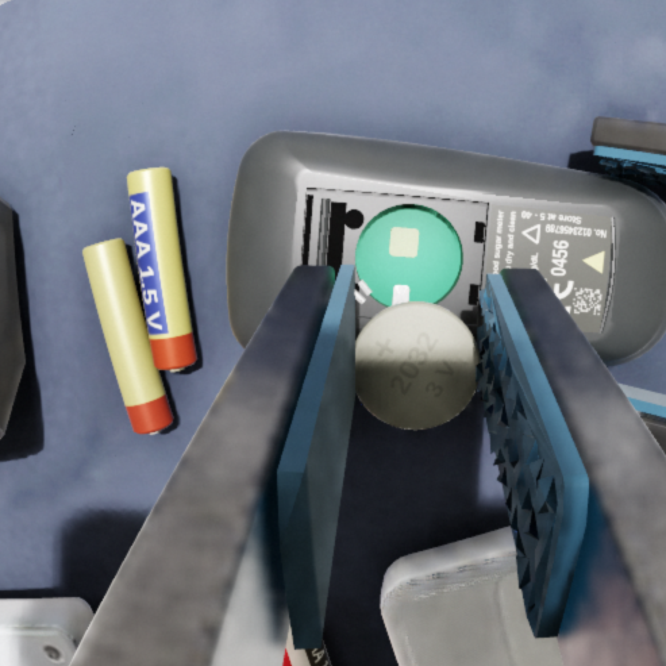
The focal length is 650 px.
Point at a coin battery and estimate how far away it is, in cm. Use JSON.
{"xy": [420, 353], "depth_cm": 9.8}
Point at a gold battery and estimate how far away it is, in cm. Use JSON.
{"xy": [107, 258], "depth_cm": 12.8}
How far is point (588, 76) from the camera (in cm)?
14.0
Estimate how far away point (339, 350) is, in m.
0.073
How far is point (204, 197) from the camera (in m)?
0.137
